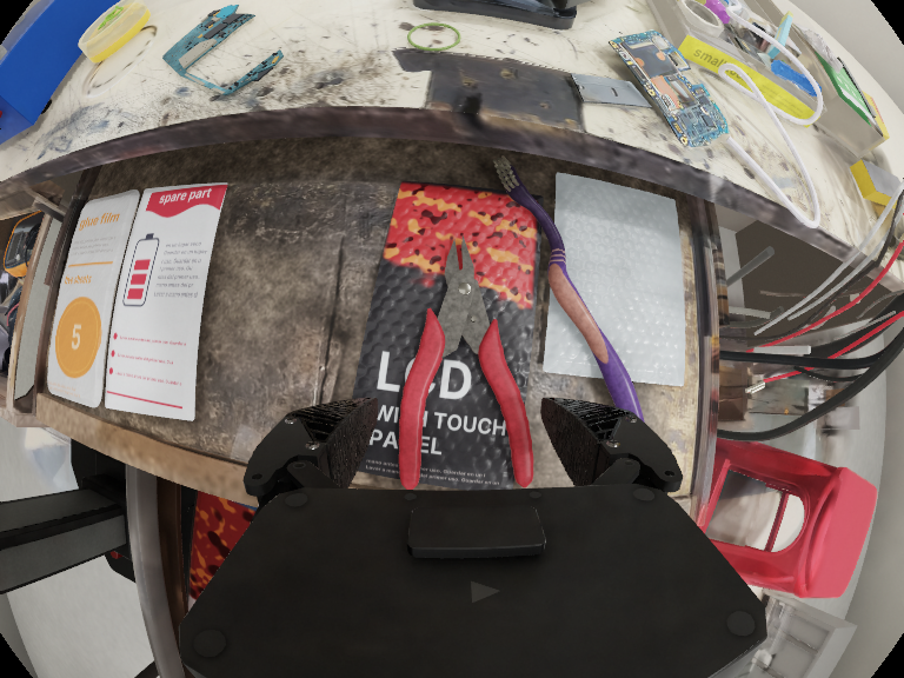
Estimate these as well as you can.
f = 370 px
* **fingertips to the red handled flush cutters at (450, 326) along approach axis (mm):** 9
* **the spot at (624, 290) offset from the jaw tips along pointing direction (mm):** 27
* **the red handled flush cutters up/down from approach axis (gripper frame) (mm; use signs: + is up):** 38
